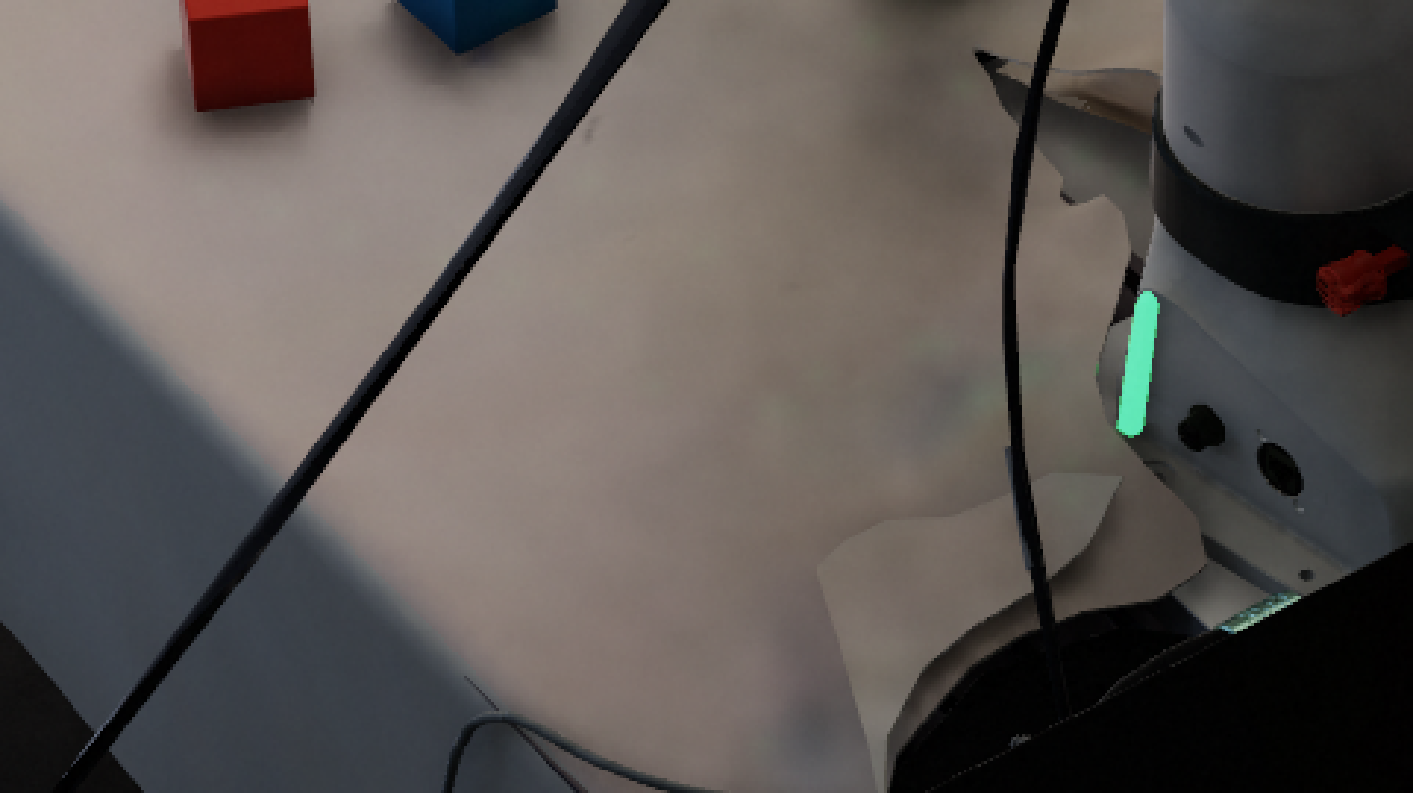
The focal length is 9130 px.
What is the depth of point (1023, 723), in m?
3.405
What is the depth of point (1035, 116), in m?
3.353
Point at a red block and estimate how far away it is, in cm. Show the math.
Location: (259, 48)
Edge pixels: (182, 29), (311, 13)
Span in the image = sqrt((311 - 182)^2 + (29 - 13)^2) = 130 px
Physical span: about 5.2 cm
Depth = focal length * physical span / span in the image = 9130 * 5.2 / 130 = 365.2 cm
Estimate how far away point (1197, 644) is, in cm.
335.6
